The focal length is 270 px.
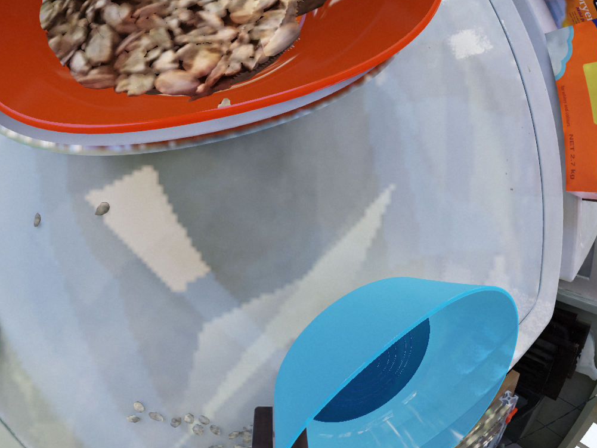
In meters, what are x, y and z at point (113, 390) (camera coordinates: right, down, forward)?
(-0.087, 0.080, 0.091)

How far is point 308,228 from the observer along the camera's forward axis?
4.31 inches

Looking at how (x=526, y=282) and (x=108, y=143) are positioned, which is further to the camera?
(x=526, y=282)

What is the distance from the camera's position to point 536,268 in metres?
0.207

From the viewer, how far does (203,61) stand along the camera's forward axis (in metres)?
0.060

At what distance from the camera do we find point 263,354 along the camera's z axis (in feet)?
0.365

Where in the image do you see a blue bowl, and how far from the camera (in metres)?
(380,438), 0.117 metres

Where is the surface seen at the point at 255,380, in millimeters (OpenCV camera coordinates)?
(-19, 74, 112)

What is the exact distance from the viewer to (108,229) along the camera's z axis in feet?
0.279

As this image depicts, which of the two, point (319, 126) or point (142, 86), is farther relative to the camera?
point (319, 126)

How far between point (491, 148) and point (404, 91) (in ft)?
0.278

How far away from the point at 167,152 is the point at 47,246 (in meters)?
0.066

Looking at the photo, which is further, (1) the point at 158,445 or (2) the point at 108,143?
(1) the point at 158,445

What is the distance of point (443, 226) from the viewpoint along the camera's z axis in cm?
13.5

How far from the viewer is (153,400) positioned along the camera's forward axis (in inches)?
3.86

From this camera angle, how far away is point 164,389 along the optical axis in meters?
0.099

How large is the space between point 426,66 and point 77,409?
0.267 m

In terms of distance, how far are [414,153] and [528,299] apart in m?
0.234
